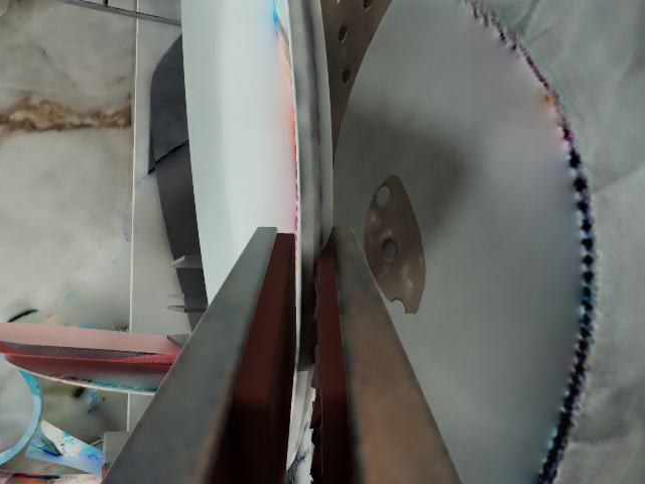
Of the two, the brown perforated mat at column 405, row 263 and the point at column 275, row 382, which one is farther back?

the brown perforated mat at column 405, row 263

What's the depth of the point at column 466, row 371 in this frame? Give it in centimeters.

16.5 cm

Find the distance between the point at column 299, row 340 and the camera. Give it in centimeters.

6.9 cm

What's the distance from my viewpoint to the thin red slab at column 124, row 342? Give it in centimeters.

30.5 cm

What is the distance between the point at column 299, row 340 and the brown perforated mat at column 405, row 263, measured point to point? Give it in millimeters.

134 mm

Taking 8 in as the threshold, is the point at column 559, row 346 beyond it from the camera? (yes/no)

no

